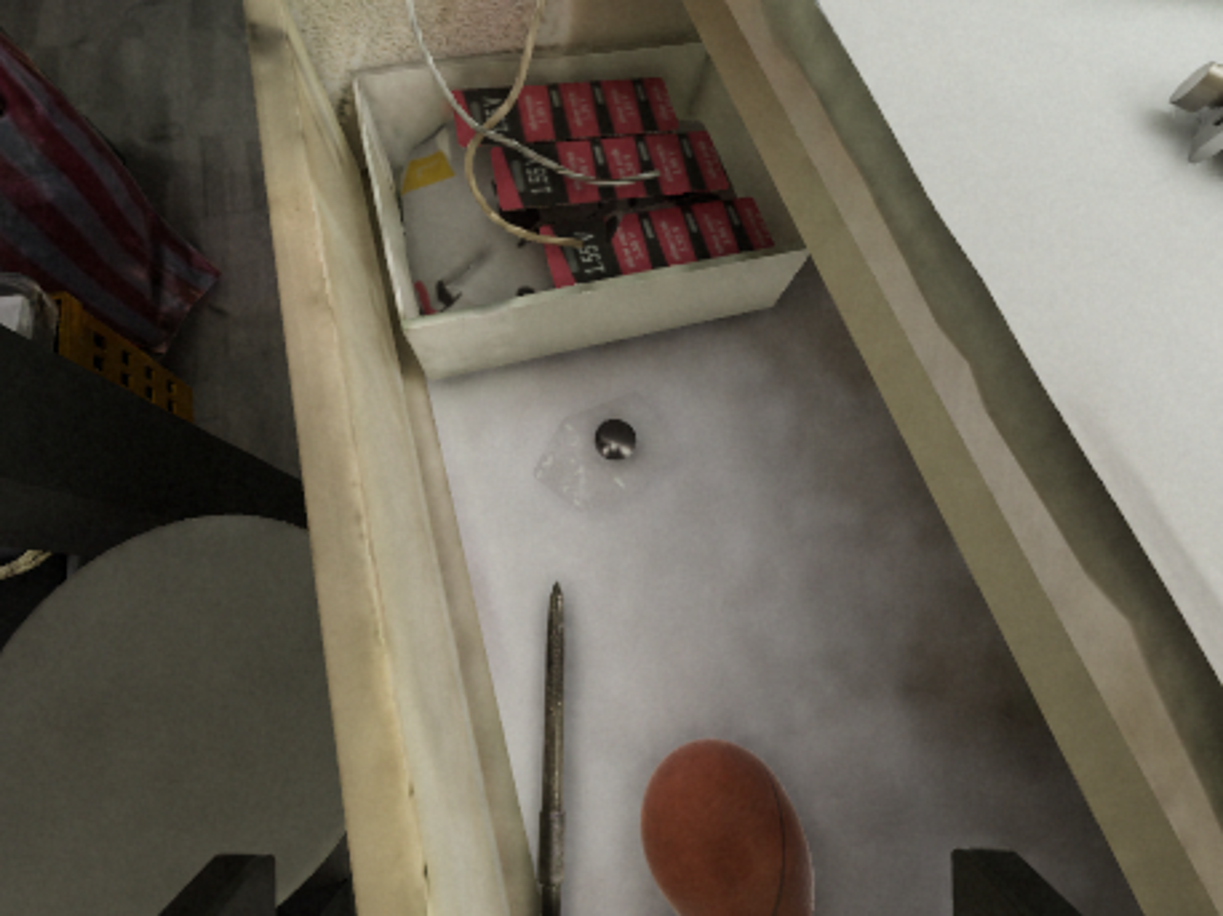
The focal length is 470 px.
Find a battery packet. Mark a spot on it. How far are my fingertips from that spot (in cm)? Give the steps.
Where the fingertips would meet: at (611, 847), depth ≈ 7.3 cm
Battery packet: at (679, 172), depth ≈ 26.6 cm
Forward = object depth - fingertip depth = 26.6 - 7.3 = 19.3 cm
Right of the fingertips ≈ 4.6 cm
Down from the fingertips ≈ -21.8 cm
Distance = √(forward² + right² + down²) = √(19.3² + 4.6² + (-21.8)²) = 29.5 cm
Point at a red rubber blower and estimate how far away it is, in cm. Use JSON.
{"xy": [708, 834], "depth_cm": 16.2}
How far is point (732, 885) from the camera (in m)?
0.156
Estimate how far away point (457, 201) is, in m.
0.278
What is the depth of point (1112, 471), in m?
0.080
